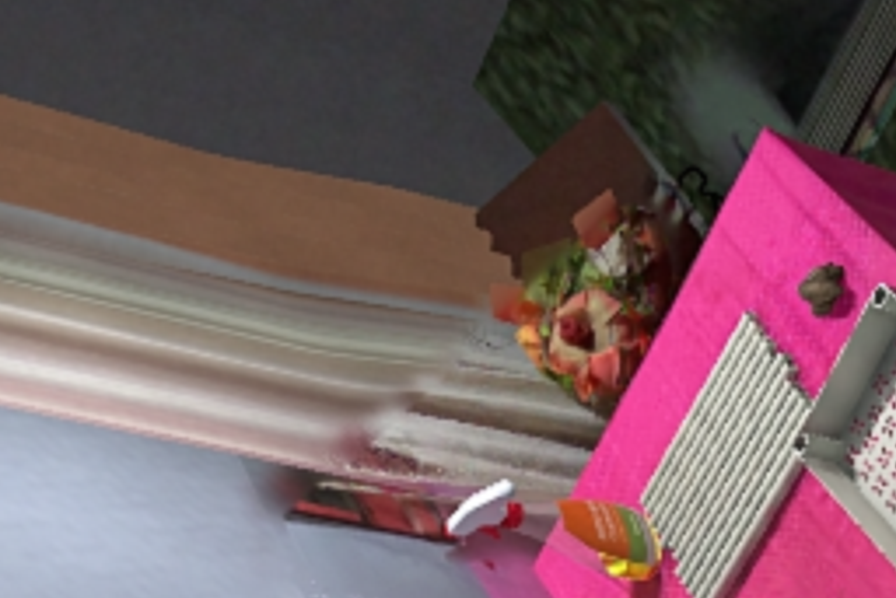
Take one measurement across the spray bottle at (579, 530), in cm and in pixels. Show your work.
Actual span ≈ 25.9 cm
Edge pixels: (462, 503), (660, 550)
Apparent span = √((660 − 462)² + (550 − 503)²) = 204 px
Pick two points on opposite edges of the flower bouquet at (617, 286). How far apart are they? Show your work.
Actual span ≈ 24.8 cm
Edge pixels: (532, 356), (668, 246)
Apparent span = √((668 − 532)² + (356 − 246)²) = 175 px
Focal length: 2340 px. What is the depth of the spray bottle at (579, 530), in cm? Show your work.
Depth = focal length × actual span ÷ apparent span = 2340 × 25.9 ÷ 204 = 297.1 cm
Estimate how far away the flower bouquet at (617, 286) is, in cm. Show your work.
Depth = focal length × actual span ÷ apparent span = 2340 × 24.8 ÷ 175 = 331.6 cm
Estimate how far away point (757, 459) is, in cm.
269.1
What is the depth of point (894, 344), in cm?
253.4
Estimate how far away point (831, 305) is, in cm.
262.6
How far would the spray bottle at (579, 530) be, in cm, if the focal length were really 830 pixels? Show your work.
Depth = focal length × actual span ÷ apparent span = 830 × 25.9 ÷ 204 = 105.4 cm
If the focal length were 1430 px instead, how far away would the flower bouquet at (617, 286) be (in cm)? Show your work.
Depth = focal length × actual span ÷ apparent span = 1430 × 24.8 ÷ 175 = 202.7 cm
